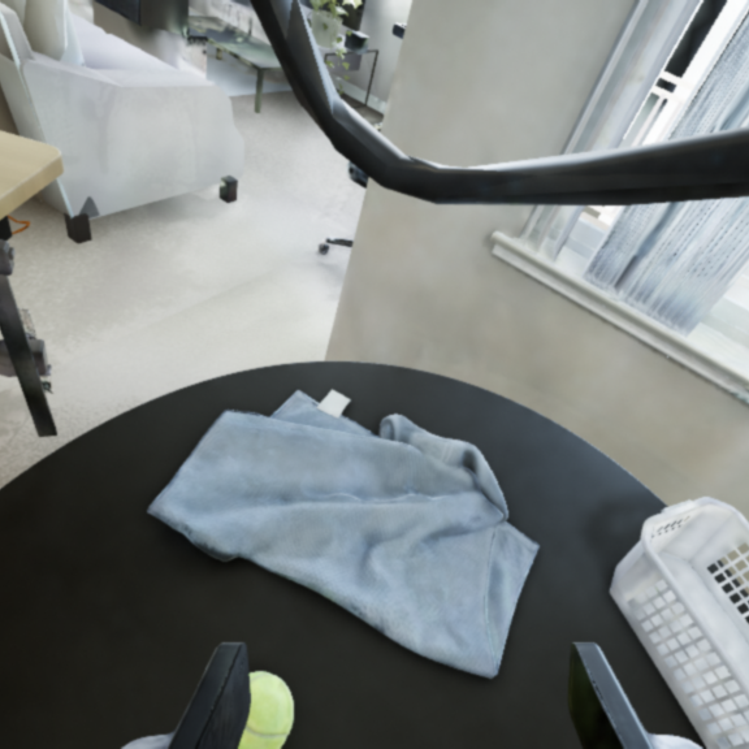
How much do the fingers need to go left or right to get in line with the spot at (334,659)? Spell it out. left by seventy-two millimetres
Give me the in-plane correction for aiming the gripper at the spot at (332,663). Spell it out. left by seventy-four millimetres and down by two hundred seventy-six millimetres
The spot at (312,600): left or right of the hand? left
